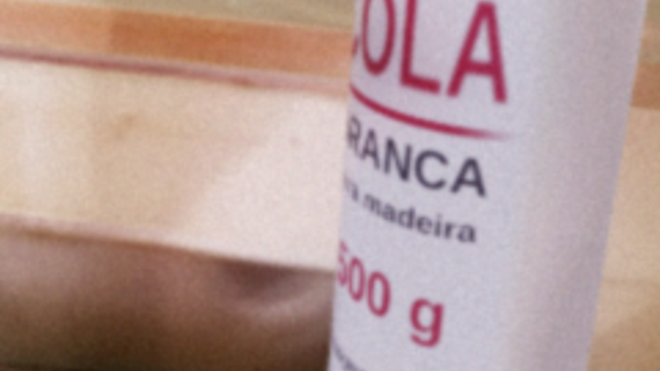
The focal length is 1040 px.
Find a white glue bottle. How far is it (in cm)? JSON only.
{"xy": [512, 67], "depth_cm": 19.4}
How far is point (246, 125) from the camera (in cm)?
27.3
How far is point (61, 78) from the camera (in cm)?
27.3
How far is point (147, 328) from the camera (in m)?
0.30
